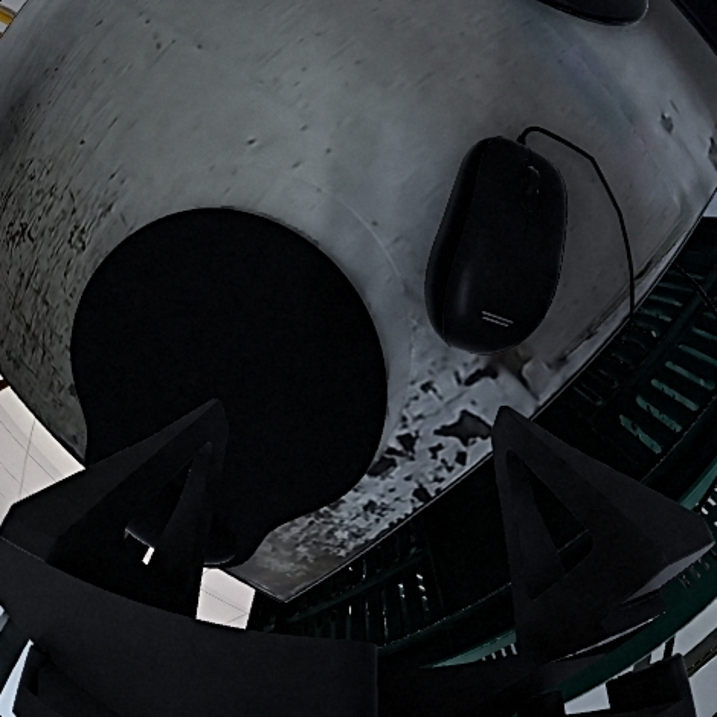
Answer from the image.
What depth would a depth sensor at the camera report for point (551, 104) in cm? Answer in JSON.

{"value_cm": 12.9}

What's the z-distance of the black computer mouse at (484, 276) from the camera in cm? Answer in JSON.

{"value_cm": 12.4}

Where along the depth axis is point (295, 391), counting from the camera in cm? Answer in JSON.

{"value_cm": 17.1}

